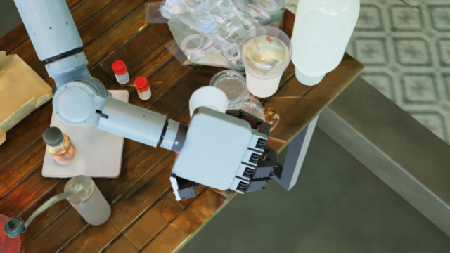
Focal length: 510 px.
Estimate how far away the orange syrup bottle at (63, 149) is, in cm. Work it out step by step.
True span ≈ 4.4 cm
Edge pixels: (52, 156), (74, 143)
Span in pixels = √((74 - 52)² + (156 - 143)²) = 26 px
Distance from the camera = focal length × true span / span in pixels = 510 × 4.4 / 26 = 86.3 cm
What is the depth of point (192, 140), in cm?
73.0
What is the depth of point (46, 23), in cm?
70.6
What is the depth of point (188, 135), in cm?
72.7
